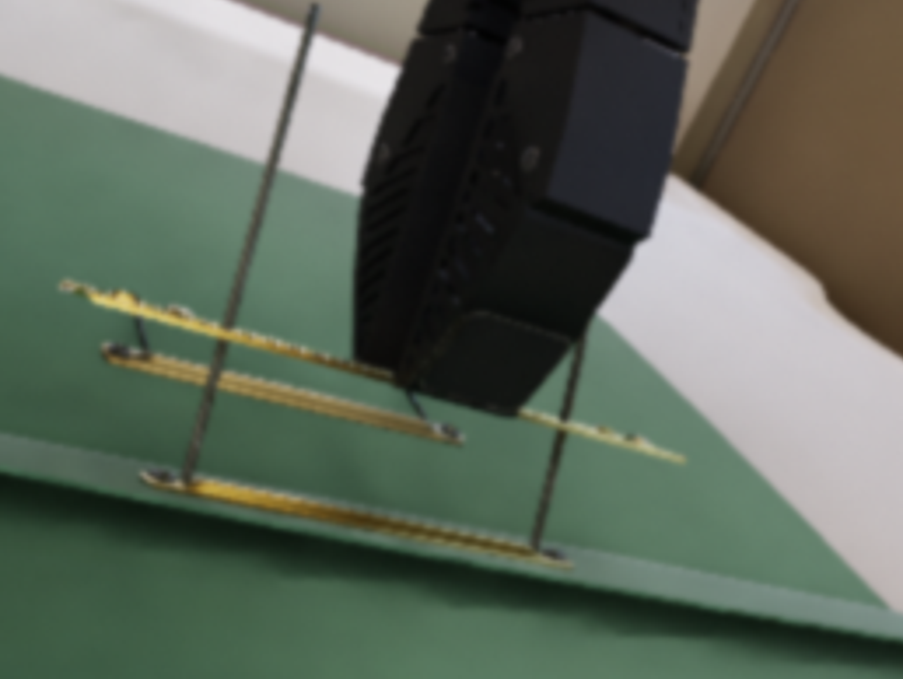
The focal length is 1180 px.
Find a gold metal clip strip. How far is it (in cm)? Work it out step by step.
Pixel: (176, 313)
Edge pixels: (63, 283), (395, 378)
Span in the image = √((395 - 63)² + (378 - 283)²) = 345 px
Actual span ≈ 6.6 cm
Depth = focal length × actual span / span in the image = 1180 × 6.6 / 345 = 22.6 cm
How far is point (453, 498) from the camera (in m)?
0.29
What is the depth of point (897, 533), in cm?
40.6
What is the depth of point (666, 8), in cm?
21.5
